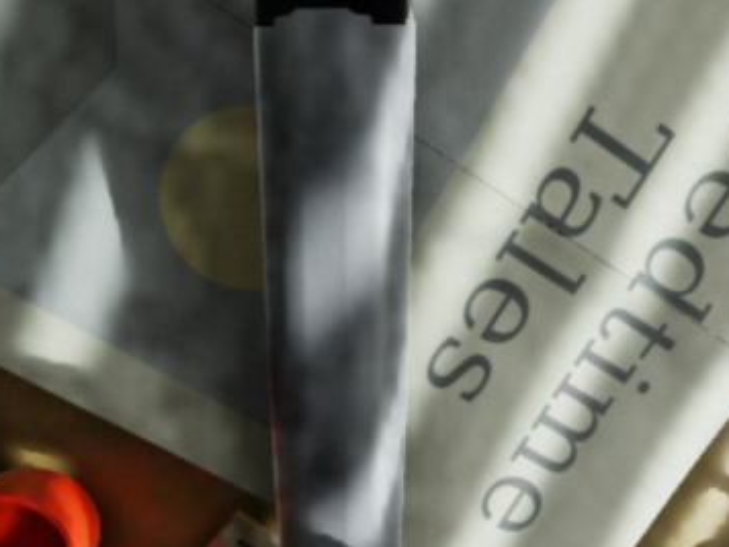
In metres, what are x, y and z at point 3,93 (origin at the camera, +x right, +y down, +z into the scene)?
(-0.063, -0.030, 0.118)

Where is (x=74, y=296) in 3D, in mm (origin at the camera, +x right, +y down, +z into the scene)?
(-54, 5, 120)

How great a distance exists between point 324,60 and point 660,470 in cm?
10.7

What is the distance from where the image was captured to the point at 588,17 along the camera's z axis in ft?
0.41

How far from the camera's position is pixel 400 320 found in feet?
0.33

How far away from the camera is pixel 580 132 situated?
0.411 ft

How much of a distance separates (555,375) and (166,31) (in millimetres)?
96

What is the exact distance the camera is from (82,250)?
0.12 m

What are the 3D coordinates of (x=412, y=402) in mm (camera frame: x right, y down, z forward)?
(10, 27, 126)

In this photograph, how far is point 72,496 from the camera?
0.14 metres

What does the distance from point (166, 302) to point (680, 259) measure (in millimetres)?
101

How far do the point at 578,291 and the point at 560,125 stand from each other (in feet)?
0.10

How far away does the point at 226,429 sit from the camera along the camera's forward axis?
0.406 ft

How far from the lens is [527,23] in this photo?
123 millimetres

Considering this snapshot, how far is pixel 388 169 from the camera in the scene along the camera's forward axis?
95mm

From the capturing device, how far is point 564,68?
0.408 ft
